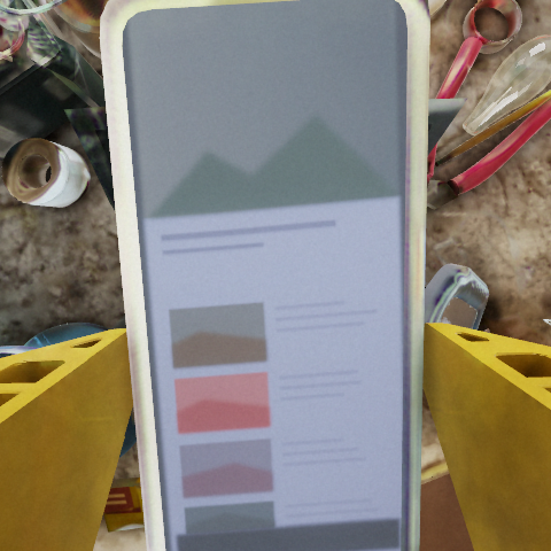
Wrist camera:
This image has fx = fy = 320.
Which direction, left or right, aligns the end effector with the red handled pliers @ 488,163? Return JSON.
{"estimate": "right"}

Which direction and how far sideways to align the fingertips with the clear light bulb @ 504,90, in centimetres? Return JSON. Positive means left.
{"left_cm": -18.1}

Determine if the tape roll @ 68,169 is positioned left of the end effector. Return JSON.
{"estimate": true}

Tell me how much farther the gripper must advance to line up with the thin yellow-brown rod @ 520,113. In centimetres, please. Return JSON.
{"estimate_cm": 23.2}

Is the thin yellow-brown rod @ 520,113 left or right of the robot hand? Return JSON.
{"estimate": "right"}

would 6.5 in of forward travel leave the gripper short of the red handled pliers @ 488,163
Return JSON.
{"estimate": true}

